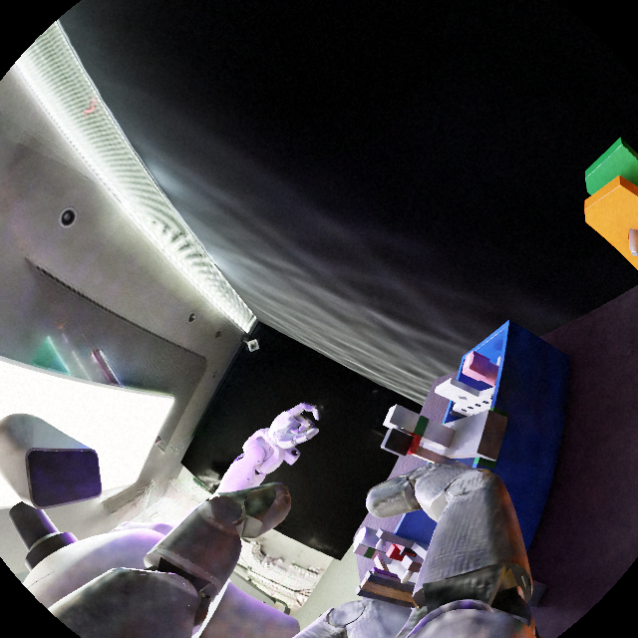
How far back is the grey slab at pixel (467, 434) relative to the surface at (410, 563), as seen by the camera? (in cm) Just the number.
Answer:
7.2
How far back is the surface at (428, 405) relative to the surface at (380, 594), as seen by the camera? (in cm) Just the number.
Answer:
55.3
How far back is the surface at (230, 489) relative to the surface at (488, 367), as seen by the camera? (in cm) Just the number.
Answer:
32.7
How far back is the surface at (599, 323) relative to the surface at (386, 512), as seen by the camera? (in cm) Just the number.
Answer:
12.6
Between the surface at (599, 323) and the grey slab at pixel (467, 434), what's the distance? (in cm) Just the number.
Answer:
22.4
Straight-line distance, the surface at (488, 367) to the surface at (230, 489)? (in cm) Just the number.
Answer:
69.5
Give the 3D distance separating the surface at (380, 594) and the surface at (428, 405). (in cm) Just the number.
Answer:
61.9
